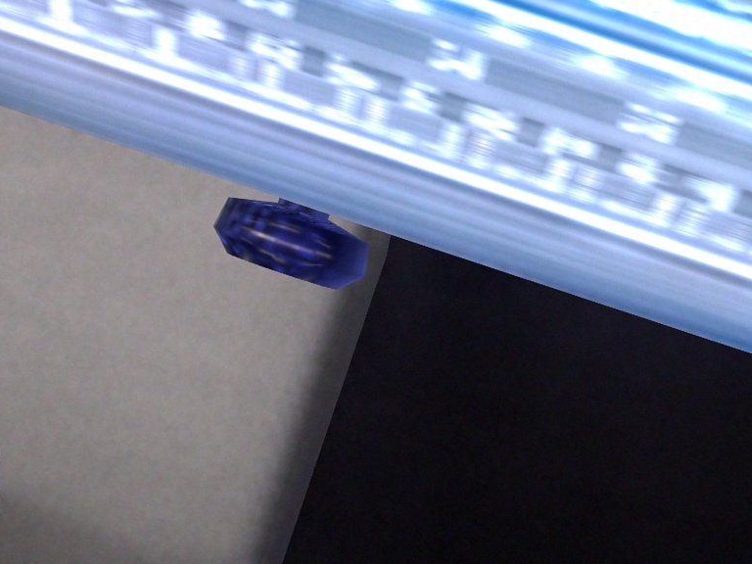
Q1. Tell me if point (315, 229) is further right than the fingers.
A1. no

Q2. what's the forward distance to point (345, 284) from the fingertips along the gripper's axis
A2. 3.3 inches

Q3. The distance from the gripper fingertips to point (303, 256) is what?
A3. 3.7 inches

